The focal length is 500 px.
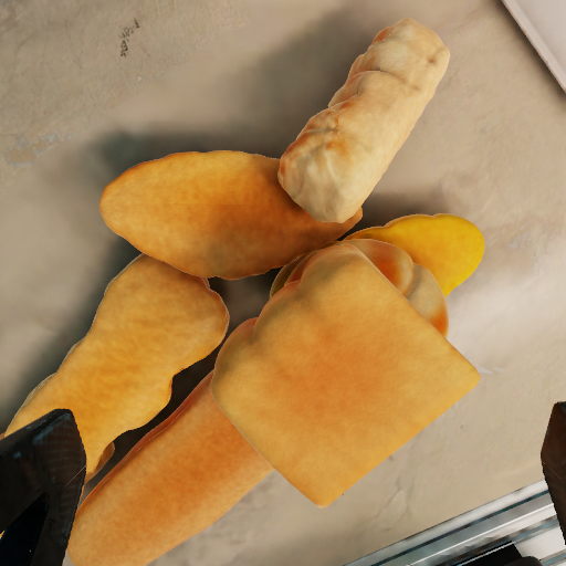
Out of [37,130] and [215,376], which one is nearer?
[215,376]

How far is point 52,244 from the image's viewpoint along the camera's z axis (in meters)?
0.304

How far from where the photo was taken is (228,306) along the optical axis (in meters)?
0.316

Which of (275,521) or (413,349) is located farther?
(275,521)

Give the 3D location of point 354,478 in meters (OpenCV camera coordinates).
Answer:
(0.029, 0.078, 0.200)

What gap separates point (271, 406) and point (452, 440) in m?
0.197

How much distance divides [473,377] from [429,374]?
1.7 centimetres

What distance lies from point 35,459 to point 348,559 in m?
0.337

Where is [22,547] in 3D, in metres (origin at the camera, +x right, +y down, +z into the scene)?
(-0.041, 0.042, 0.079)

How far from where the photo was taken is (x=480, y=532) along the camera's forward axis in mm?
358

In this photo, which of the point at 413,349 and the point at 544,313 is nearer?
the point at 413,349

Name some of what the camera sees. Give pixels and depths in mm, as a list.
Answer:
- square bread loaf (345,364): 190 mm
- tapered bread roll (197,194): 254 mm
- pale ridged bread roll (307,169): 224 mm

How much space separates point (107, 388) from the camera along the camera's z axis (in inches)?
11.20

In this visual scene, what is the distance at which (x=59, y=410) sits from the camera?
0.088 m

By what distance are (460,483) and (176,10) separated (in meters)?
0.351

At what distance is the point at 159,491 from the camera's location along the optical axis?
0.285 meters

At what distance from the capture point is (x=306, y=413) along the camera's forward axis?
0.641 feet

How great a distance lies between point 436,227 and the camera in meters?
0.274
